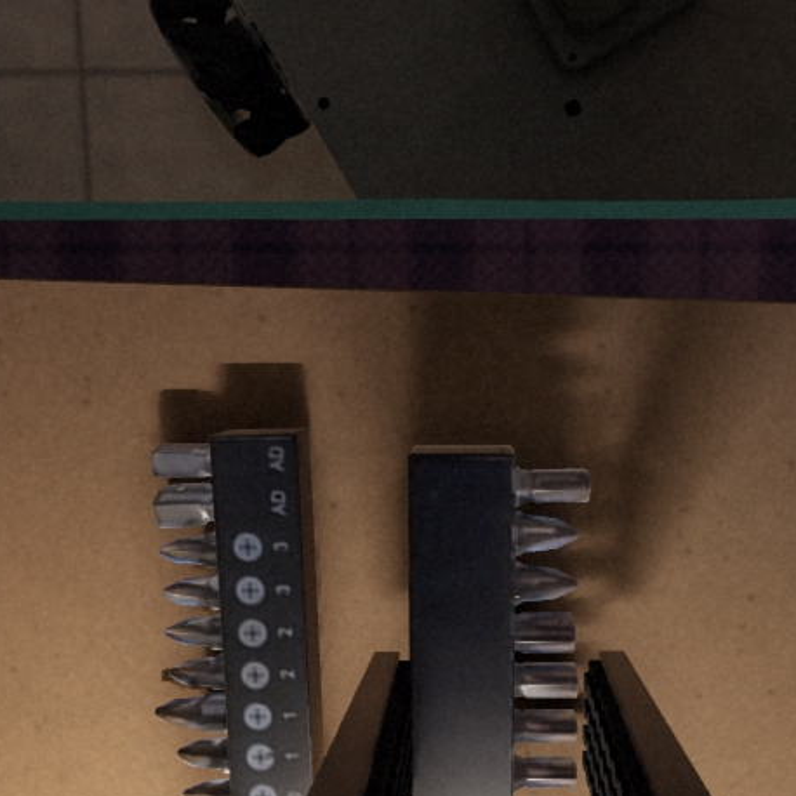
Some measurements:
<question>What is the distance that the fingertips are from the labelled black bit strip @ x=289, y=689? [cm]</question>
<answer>around 4.3 centimeters</answer>
